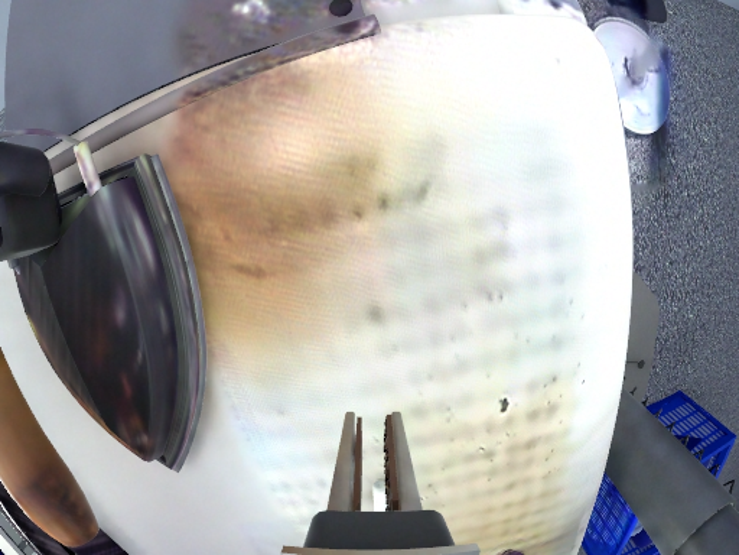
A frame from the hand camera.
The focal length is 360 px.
From the camera, how far is the point at (178, 246)? (Unit: mm) Answer: 191mm
From the camera, how far is the dark clothes iron located at (62, 250)? (Unit: mm) Answer: 155mm
From the camera, how far is the point at (589, 166)? (Unit: mm) Answer: 189mm
From the camera, how far is the point at (133, 140)? (Unit: mm) Answer: 185mm
